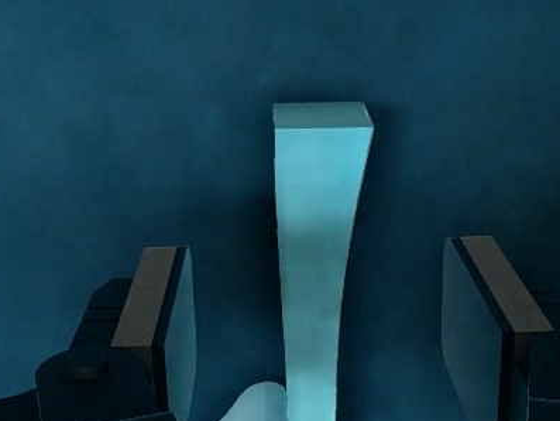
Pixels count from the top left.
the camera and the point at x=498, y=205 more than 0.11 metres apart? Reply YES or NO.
YES.
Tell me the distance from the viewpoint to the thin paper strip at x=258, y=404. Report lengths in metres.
0.190
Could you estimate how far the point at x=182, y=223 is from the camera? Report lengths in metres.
0.188
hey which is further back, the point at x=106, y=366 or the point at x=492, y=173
point at x=492, y=173
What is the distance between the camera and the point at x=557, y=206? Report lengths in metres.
0.188
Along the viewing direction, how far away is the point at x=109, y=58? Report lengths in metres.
0.177
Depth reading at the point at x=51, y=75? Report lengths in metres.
0.178
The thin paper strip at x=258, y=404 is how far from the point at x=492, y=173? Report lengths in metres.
0.063
